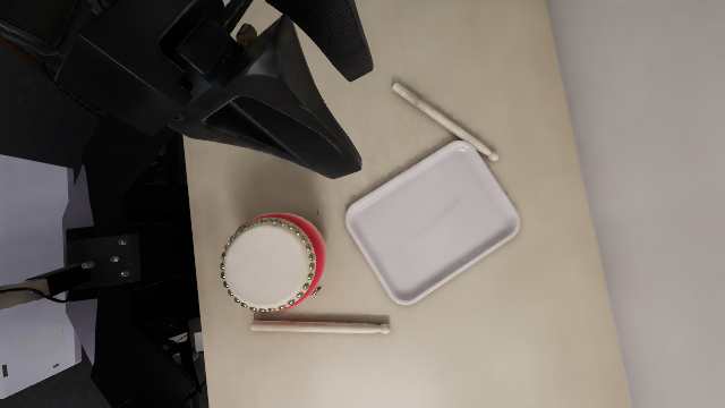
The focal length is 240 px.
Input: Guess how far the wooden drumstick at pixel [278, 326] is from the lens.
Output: 38.7 centimeters
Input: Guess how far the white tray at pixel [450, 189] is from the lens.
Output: 42.4 centimeters
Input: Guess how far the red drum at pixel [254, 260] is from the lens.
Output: 30.5 centimeters
